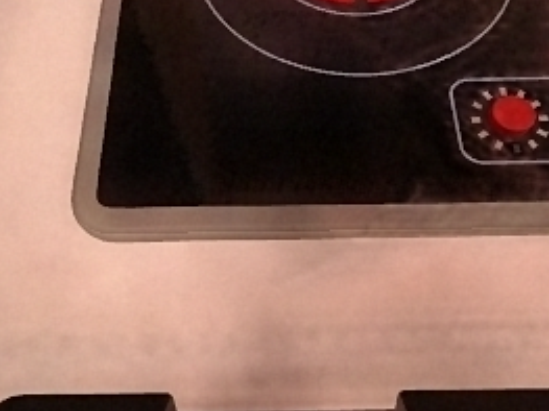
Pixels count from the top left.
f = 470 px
does the camera sit more than 0.2 meters from pixel (x=145, y=255)
(yes/no) -> no
Tell me the distance between the camera and pixel (x=272, y=53). Report lengths in m. -> 0.149 meters
Can you tell how far pixel (x=232, y=32) is from the camera? Report lengths in m. -> 0.153 meters
Compute the depth of pixel (x=524, y=207) in camera coordinates. Report lengths in m. -> 0.124 meters
Between pixel (x=49, y=228) and pixel (x=357, y=405), which is further from where the shot was taken? -> pixel (x=49, y=228)
